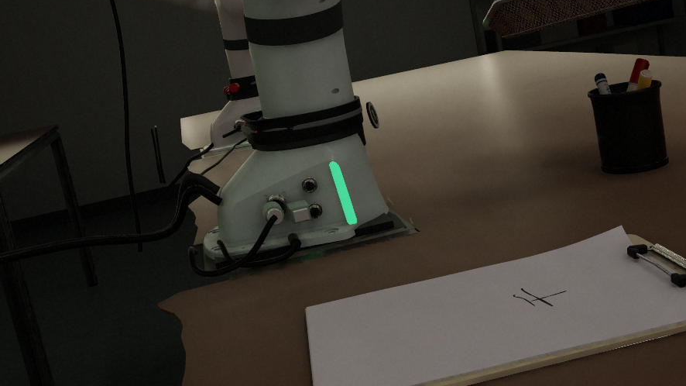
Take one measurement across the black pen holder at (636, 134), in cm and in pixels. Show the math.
Actual size ~ 8.0 cm
Edge pixels: (596, 131), (663, 124)
Size in the image = sqrt((663 - 596)**2 + (131 - 124)**2) = 67 px
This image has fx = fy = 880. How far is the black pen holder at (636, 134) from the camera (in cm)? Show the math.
Distance from the camera = focal length * actual size / size in the image = 880 * 8.0 / 67 = 105.1 cm
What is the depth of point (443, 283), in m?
0.784
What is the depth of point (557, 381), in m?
0.569
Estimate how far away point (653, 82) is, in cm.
110.0
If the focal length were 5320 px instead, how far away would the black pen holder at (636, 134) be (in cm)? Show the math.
Distance from the camera = focal length * actual size / size in the image = 5320 * 8.0 / 67 = 635.2 cm
